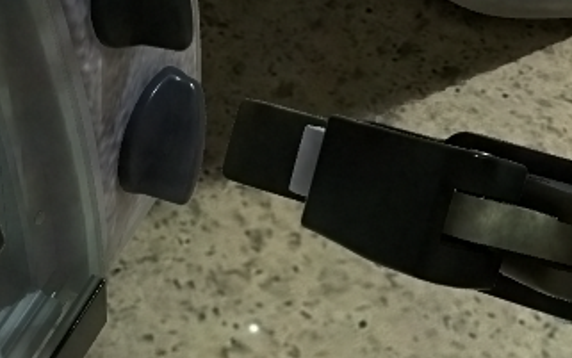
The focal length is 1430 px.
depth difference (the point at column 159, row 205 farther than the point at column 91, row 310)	92 mm
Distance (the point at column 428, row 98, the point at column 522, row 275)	258 mm
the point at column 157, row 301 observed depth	497 mm
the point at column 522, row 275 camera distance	309 mm
